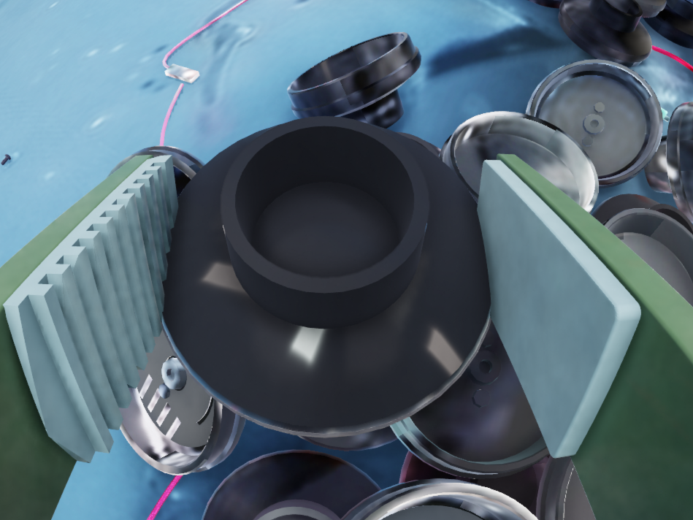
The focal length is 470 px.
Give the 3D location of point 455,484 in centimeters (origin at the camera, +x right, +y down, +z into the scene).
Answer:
(2.6, 5.3, 10.0)

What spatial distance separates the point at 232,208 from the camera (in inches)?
2.45

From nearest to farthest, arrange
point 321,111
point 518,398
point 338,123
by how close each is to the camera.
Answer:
point 338,123
point 518,398
point 321,111

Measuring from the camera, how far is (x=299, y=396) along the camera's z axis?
67mm

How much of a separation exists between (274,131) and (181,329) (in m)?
0.034

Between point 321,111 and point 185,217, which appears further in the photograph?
point 321,111

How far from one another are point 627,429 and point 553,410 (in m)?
0.012

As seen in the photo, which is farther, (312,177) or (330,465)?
(330,465)

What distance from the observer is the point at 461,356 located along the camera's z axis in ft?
0.235

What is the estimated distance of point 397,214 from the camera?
0.250 feet

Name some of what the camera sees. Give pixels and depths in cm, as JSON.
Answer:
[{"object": "black housing", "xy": [325, 234], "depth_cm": 7.8}]

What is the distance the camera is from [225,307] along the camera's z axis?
7.0cm

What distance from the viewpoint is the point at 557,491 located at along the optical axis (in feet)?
0.328

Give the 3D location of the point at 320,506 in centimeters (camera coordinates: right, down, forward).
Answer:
(-0.6, 6.8, 11.8)

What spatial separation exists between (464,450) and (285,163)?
0.088m

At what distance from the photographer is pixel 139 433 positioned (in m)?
0.134

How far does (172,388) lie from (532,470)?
0.113 metres

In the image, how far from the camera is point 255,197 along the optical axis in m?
0.074
